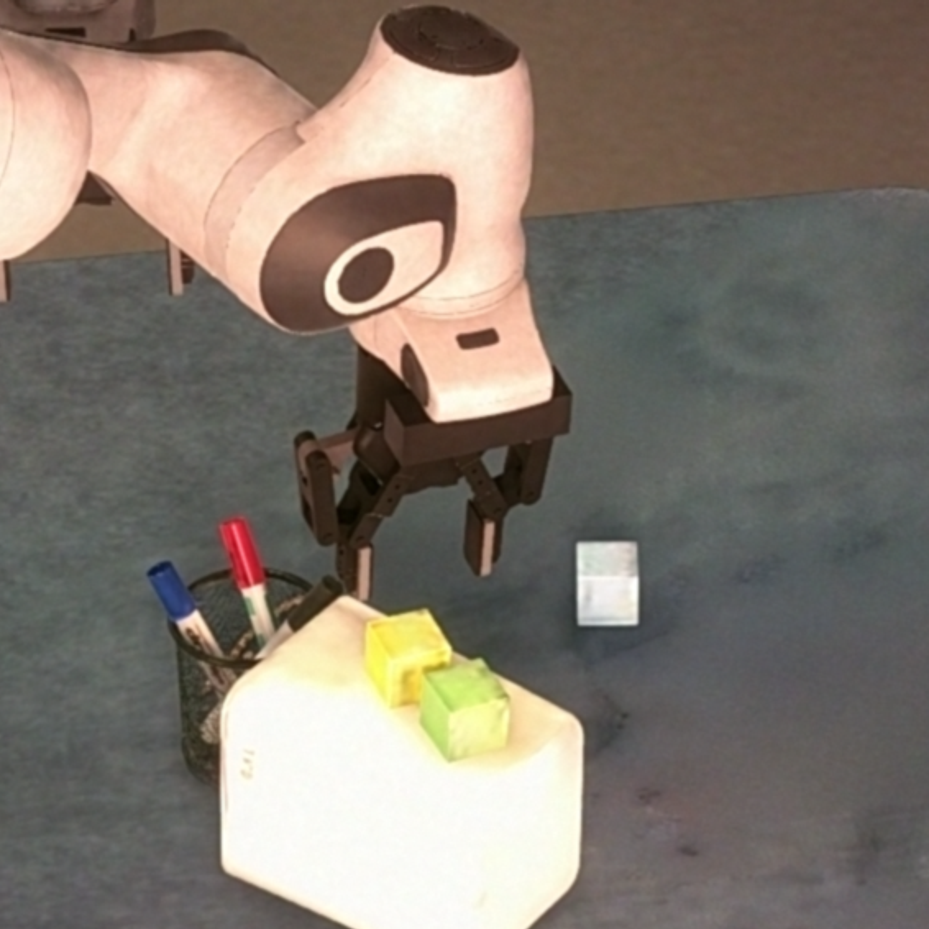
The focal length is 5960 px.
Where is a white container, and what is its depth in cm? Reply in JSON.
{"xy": [432, 875], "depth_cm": 313.2}
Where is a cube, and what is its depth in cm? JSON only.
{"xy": [608, 583], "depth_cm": 340.1}
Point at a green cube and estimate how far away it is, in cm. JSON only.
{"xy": [458, 727], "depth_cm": 310.9}
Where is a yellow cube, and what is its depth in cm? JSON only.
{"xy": [393, 662], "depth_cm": 313.3}
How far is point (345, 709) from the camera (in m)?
3.153
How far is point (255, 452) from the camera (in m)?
3.563
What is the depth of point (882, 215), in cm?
375.0
